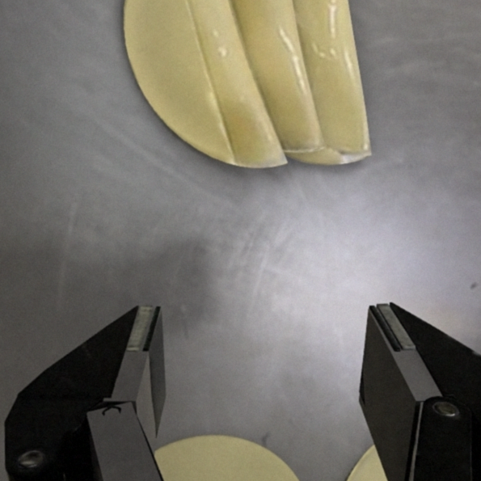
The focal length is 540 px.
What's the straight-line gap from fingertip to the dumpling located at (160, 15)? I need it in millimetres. 124 mm
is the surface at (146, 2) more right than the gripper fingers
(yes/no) No
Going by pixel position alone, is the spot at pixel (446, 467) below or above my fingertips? Below
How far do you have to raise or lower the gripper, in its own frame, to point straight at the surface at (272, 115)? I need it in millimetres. Up: 48 mm
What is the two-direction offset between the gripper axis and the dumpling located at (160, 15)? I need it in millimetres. Left: 33 mm; up: 82 mm
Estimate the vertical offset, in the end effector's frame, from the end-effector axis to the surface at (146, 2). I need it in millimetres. Up: 87 mm
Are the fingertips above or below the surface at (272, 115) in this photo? Below
